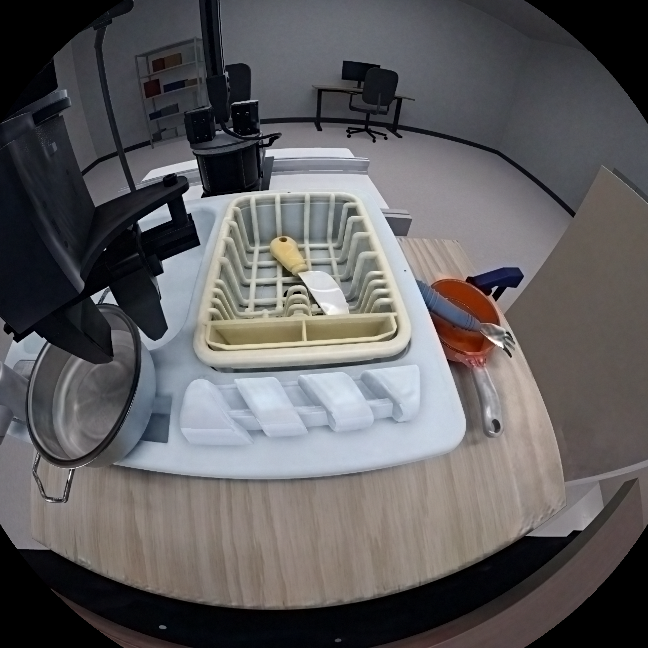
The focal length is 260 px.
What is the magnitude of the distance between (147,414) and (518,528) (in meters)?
0.31

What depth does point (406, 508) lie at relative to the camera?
16.4cm

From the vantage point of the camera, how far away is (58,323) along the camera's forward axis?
2.45 inches

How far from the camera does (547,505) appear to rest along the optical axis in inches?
5.82

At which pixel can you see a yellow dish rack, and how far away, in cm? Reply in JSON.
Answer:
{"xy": [305, 348], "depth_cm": 14.1}

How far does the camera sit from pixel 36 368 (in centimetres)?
9.2

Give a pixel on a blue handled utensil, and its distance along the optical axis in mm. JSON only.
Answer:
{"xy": [449, 314], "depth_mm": 232}

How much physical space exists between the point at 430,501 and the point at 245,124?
0.45 m

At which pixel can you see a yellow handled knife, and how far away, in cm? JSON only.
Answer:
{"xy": [329, 306], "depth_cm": 20.7}

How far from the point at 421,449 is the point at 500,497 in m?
0.15

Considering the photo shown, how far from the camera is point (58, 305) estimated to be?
4.2 cm

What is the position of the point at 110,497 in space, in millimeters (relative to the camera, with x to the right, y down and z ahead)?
(-190, 154, 141)

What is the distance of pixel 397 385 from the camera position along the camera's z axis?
117mm

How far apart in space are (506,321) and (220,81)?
46.4cm

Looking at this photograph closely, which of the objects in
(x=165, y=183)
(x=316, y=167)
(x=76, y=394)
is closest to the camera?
(x=165, y=183)

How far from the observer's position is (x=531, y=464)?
17.6 cm

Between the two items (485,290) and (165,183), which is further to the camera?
(485,290)

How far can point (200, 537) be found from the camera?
5.48 inches

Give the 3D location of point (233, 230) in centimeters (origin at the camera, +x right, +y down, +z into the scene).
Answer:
(-8.0, -8.3, 21.3)

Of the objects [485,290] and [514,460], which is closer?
[514,460]
